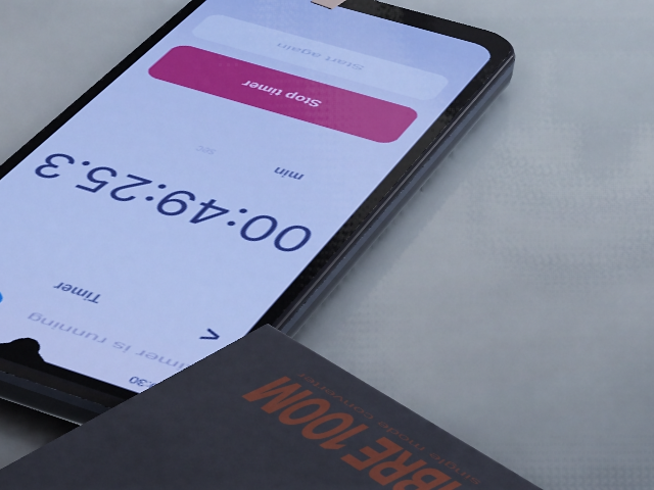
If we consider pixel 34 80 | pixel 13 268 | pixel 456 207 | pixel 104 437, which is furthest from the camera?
pixel 34 80

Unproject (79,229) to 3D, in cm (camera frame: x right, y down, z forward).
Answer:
(-4.8, -0.3, 48.5)

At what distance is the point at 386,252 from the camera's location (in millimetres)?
504

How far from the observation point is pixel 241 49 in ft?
1.803

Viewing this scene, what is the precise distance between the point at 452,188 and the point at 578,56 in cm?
6.9

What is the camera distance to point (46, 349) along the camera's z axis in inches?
17.77

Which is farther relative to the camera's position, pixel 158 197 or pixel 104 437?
pixel 158 197

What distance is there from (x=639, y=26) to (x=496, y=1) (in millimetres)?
35

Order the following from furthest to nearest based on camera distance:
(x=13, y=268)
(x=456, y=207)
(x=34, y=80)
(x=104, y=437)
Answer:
(x=34, y=80) → (x=456, y=207) → (x=13, y=268) → (x=104, y=437)

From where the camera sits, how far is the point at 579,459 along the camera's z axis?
1.478 ft

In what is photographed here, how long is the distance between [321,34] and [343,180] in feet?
0.203

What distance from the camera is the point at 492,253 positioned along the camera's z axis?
0.506 m

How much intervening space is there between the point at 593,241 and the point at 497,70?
0.182 ft

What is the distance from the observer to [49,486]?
1.290 ft

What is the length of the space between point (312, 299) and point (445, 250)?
0.042 m

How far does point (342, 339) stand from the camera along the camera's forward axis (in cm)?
47.8

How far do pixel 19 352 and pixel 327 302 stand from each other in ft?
0.222

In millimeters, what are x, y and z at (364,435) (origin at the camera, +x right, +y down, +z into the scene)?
(6, 31, 409)

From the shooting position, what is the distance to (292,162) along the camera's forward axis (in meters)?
0.511

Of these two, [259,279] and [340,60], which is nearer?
[259,279]

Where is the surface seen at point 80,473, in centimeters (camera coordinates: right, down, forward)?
(-3.9, 3.6, 39.6)

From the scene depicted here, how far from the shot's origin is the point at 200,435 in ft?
1.334

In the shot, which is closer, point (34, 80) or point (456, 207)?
point (456, 207)
